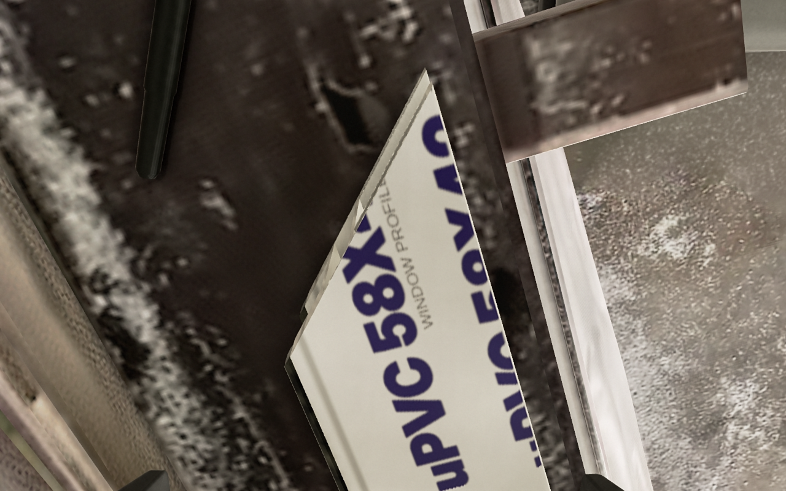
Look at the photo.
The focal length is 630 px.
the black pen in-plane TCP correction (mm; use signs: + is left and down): [56, -73]
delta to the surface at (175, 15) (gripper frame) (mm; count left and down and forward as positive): [53, -77, 92]
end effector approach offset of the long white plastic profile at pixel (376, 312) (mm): 59
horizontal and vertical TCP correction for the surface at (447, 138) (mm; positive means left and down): [-16, -51]
